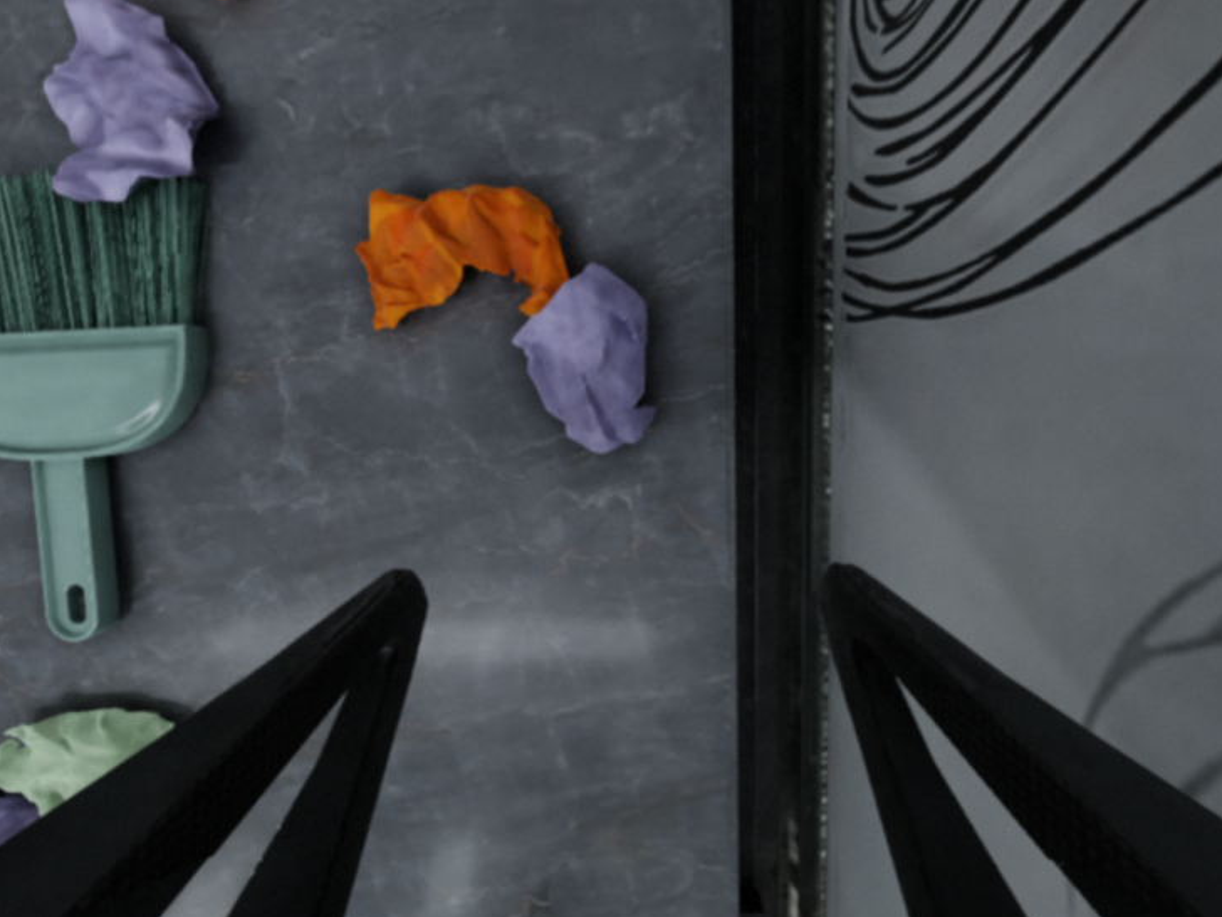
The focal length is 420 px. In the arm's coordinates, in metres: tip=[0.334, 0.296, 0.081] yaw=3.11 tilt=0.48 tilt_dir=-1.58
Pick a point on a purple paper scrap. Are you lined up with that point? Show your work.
Purple paper scrap: at (593, 398)
Going straight down, the gripper lands at: (623, 501)
Error right in the image ≈ -0.010 m
Error up in the image ≈ 0.045 m
Image right, in the arm's axes = (cos(yaw), sin(yaw)) = (cos(3.11), sin(3.11)) = (-1.000, 0.032)
Image up, in the arm's axes = (-sin(yaw), cos(yaw)) = (-0.032, -1.000)
Move = error right × image right + error up × image up = -0.010 × (-1.000, 0.032) + 0.045 × (-0.032, -1.000) = (0.009, -0.045) m
Target = tip + move = (0.334, 0.296) + (0.009, -0.045) = (0.343, 0.251) m
Distance to move = √(0.009² + (-0.045)²) = 0.046 m
Lined up (within 0.02 m)? 0.046 ≥ 0.02, so no
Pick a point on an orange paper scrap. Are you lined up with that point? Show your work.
Orange paper scrap: at (437, 227)
Going straight down, the gripper lands at: (623, 501)
Error right in the image ≈ -0.068 m
Error up in the image ≈ 0.108 m
Image right, in the arm's axes = (cos(yaw), sin(yaw)) = (cos(3.11), sin(3.11)) = (-1.000, 0.032)
Image up, in the arm's axes = (-sin(yaw), cos(yaw)) = (-0.032, -1.000)
Move = error right × image right + error up × image up = -0.068 × (-1.000, 0.032) + 0.108 × (-0.032, -1.000) = (0.065, -0.110) m
Target = tip + move = (0.334, 0.296) + (0.065, -0.110) = (0.399, 0.186) m
Distance to move = √(0.065² + (-0.110)²) = 0.128 m
Lined up (within 0.02 m)? 0.128 ≥ 0.02, so no
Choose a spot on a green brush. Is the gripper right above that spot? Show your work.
Green brush: at (73, 373)
Going straight down, the gripper lands at: (623, 501)
Error right in the image ≈ -0.227 m
Error up in the image ≈ 0.056 m
Image right, in the arm's axes = (cos(yaw), sin(yaw)) = (cos(3.11), sin(3.11)) = (-1.000, 0.032)
Image up, in the arm's axes = (-sin(yaw), cos(yaw)) = (-0.032, -1.000)
Move = error right × image right + error up × image up = -0.227 × (-1.000, 0.032) + 0.056 × (-0.032, -1.000) = (0.225, -0.063) m
Target = tip + move = (0.334, 0.296) + (0.225, -0.063) = (0.559, 0.233) m
Distance to move = √(0.225² + (-0.063)²) = 0.234 m
Lined up (within 0.02 m)? 0.234 ≥ 0.02, so no
